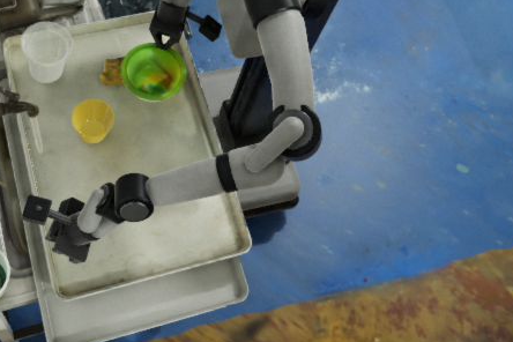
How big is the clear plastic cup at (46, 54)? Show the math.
Actual size: about 13.6 cm
Edges: (46, 22), (46, 82)
Apparent size = 82 - 22 = 60 px
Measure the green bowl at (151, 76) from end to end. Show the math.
Actual size: about 13.7 cm
Edges: (121, 72), (185, 72)
Apparent size = 185 - 121 = 64 px
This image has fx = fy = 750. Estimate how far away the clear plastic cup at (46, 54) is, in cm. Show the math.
Distance = focal length * actual size / apparent size = 750 * 13.6 / 60 = 170.0 cm
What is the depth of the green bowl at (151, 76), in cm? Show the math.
Distance = focal length * actual size / apparent size = 750 * 13.7 / 64 = 160.5 cm
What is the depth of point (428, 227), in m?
2.49
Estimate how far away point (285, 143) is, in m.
1.15
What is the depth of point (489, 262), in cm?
245.9
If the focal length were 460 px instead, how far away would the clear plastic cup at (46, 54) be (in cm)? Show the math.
Distance = focal length * actual size / apparent size = 460 * 13.6 / 60 = 104.3 cm
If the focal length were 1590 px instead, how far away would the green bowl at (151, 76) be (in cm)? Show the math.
Distance = focal length * actual size / apparent size = 1590 * 13.7 / 64 = 340.4 cm
